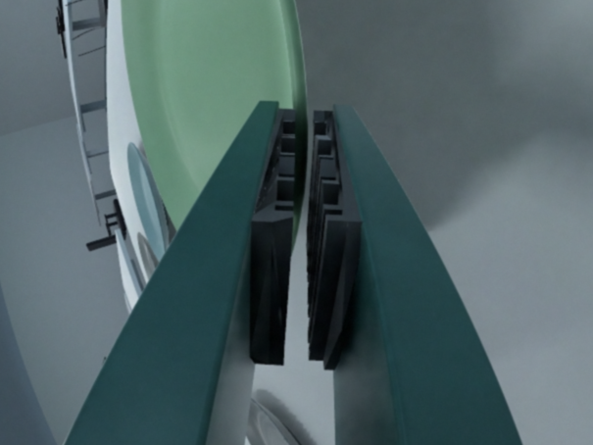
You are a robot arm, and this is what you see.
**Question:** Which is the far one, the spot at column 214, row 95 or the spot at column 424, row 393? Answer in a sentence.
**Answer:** The spot at column 214, row 95 is deeper.

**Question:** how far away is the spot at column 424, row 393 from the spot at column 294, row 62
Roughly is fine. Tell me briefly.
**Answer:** About 6 cm, straight-line.

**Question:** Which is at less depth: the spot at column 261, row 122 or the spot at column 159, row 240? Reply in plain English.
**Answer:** The spot at column 261, row 122, by the look of it.

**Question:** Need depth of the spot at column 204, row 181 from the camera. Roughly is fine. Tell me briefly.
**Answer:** 17 cm or so.

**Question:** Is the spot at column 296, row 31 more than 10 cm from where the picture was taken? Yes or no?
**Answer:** No

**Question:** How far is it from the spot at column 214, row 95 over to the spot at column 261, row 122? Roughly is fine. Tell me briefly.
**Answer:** approx 8 cm

